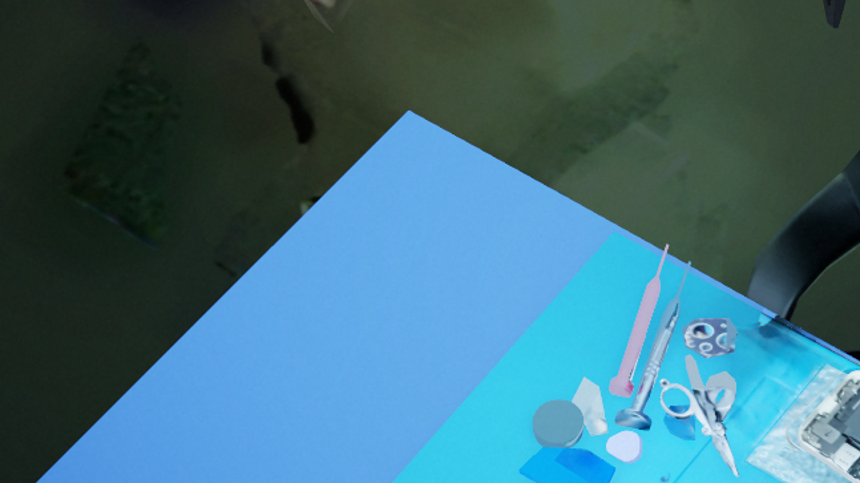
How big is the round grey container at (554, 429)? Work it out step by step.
Physical span ≈ 3.4 cm
Edges: (531, 423), (583, 423)
Apparent span = 583 - 531 = 52 px
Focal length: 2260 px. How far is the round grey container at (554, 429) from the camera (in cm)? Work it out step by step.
Depth = focal length · physical span / apparent span = 2260 · 3.4 / 52 = 147.8 cm
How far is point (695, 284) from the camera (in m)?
1.565
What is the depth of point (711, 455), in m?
1.474
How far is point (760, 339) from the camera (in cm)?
153.1
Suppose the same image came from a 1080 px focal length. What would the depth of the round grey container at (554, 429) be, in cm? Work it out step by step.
Depth = focal length · physical span / apparent span = 1080 · 3.4 / 52 = 70.6 cm
